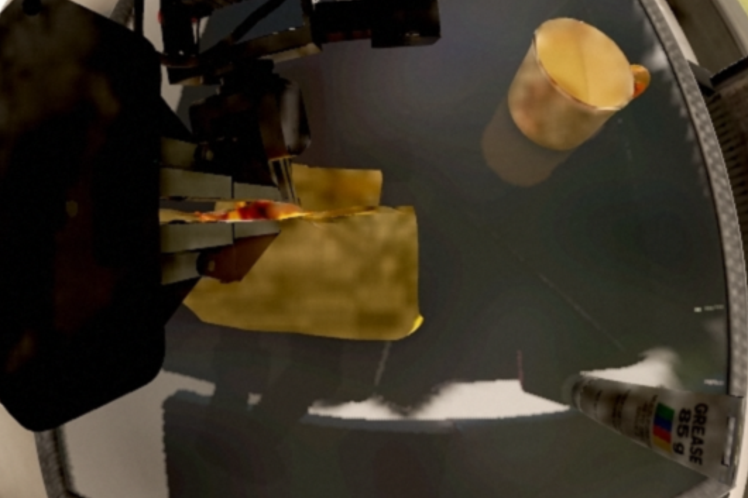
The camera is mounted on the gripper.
<question>Does the hand have to go higher or lower in its camera image to point at the cream mug at (584,90)?
A. up
B. down</question>
<answer>A.</answer>
<question>How much do the fingers need to go left or right to get in line with the cream mug at (584,90)?
A. left 22 cm
B. right 22 cm</question>
<answer>B.</answer>
<question>Project the fingertip-to-cream mug at (584,90) vector onto the approach axis: how long is it?
A. 28 cm
B. 19 cm
C. 59 cm
D. 40 cm</question>
<answer>B.</answer>
